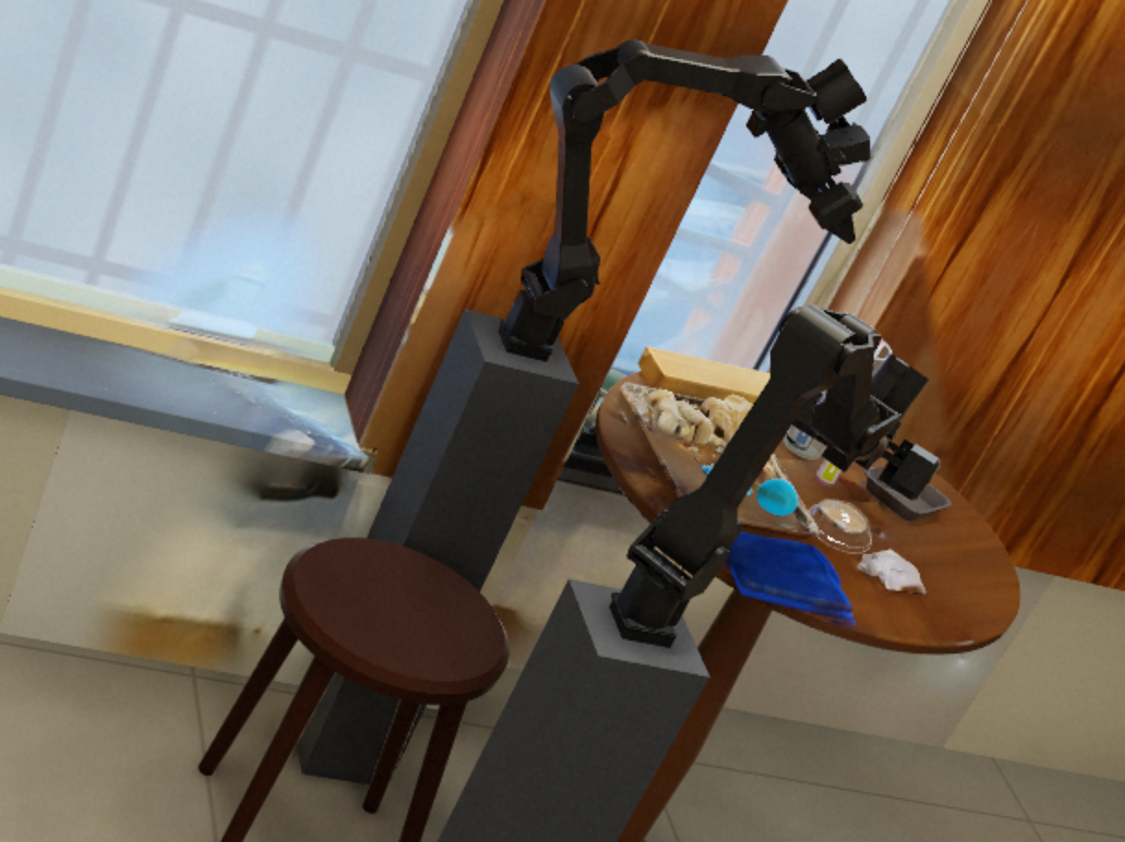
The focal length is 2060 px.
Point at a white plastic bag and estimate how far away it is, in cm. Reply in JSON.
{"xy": [889, 565], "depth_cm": 264.3}
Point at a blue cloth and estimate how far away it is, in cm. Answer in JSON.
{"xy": [747, 562], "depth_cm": 251.0}
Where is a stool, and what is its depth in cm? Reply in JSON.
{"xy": [359, 601], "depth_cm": 272.0}
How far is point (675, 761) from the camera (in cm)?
295.6
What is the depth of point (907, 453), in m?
2.562
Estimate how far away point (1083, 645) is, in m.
3.778
